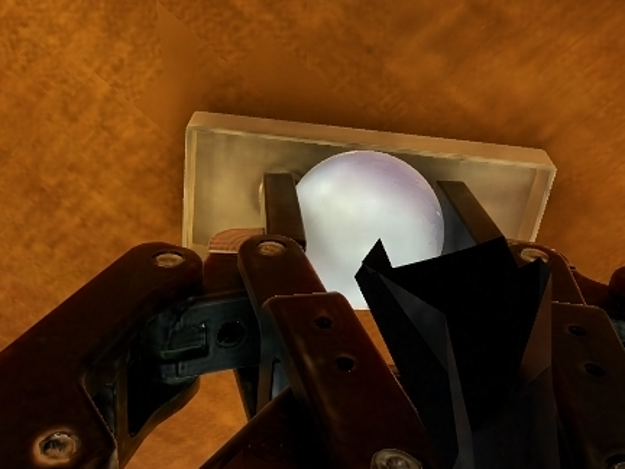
Report the depth value at the spot at pixel <575, 222>. Measure in cm. Tell me briefly.

18.5 centimetres from the camera.

Give me the direct distance from the spot at pixel <185, 397> to the spot at pixel <575, 222>. Measure in cm. Answer in a sentence.

That's roughly 11.3 centimetres.

How far off is the spot at pixel <185, 397> from whoever took this picture (cm)? Tell me briefly.

12.4 centimetres from the camera.

With the spot at pixel <204, 351> as zero, what's the depth of the spot at pixel <10, 225> (cm)? Tell me briefly.

6.8 centimetres farther.

How much distance lies between the spot at pixel <10, 225> and the spot at pixel <384, 113>, point to point (cm)? Tell me briefly.

Straight line: 10.9 centimetres.

